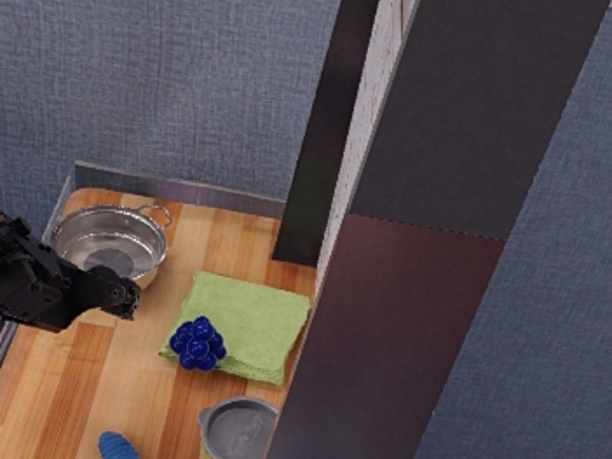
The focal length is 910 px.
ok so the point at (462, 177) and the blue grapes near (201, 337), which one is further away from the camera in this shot The blue grapes near (201, 337)
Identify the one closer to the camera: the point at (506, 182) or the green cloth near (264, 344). The point at (506, 182)
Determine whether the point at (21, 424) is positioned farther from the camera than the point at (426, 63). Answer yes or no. Yes
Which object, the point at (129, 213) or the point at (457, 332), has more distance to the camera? The point at (129, 213)
